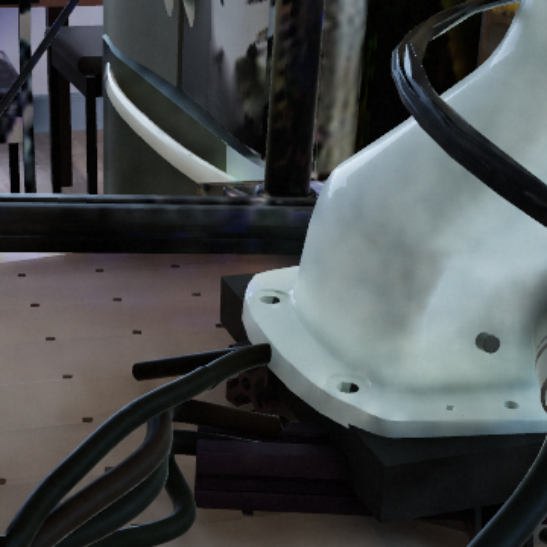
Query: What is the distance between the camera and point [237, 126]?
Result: Relative to the camera, point [237, 126] sits at a depth of 1459 mm.
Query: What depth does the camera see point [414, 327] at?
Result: The distance between the lens and point [414, 327] is 426 mm.
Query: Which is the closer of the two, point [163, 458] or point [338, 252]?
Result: In this photo, of point [163, 458] and point [338, 252], the one closer to the camera is point [163, 458].
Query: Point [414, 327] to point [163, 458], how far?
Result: A string stretched from point [414, 327] to point [163, 458] would measure 98 mm.
